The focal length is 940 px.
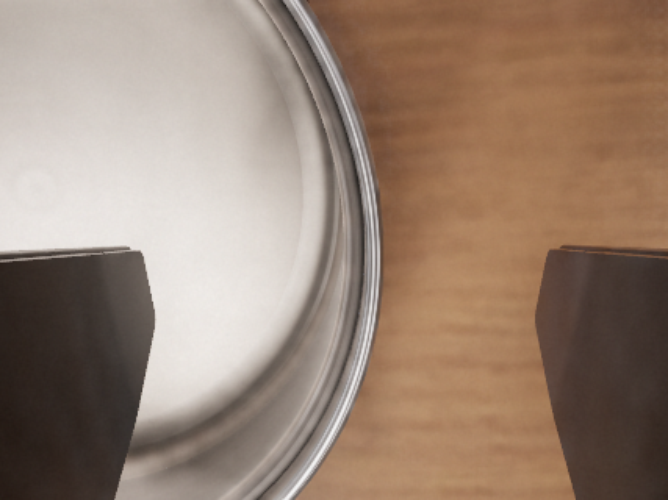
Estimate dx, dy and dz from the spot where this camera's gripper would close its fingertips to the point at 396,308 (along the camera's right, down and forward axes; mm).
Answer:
(8, 5, 30)

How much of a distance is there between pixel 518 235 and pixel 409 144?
20mm

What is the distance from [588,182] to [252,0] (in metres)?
0.052

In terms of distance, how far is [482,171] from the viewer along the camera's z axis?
0.130 metres

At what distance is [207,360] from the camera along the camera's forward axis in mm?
141

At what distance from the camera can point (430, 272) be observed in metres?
0.135

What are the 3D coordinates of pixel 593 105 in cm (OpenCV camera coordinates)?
(3.5, -1.9, 12.6)

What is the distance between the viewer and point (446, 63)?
12.6 cm

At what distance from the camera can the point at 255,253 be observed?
13.5 cm

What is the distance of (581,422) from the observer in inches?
3.55

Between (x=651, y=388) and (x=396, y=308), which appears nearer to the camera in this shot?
(x=651, y=388)

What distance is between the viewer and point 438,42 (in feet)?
0.412

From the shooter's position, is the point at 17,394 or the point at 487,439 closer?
the point at 17,394

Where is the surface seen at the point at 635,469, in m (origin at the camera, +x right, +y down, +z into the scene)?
(0.024, 0.018, 0.075)

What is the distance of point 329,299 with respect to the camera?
0.433 feet

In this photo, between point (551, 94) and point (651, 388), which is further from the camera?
point (551, 94)

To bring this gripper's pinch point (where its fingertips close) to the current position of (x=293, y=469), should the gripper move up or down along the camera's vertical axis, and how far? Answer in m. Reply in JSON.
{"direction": "down", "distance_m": 0.023}

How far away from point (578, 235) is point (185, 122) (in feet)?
0.186

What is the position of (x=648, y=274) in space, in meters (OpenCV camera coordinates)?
(0.024, 0.002, 0.071)

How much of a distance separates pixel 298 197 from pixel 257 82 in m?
0.017

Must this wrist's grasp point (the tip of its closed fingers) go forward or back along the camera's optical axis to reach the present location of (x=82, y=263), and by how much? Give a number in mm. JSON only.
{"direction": "back", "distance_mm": 26}

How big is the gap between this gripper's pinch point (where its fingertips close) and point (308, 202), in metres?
0.028

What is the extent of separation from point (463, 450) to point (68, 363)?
0.261 ft

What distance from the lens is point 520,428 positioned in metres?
0.141
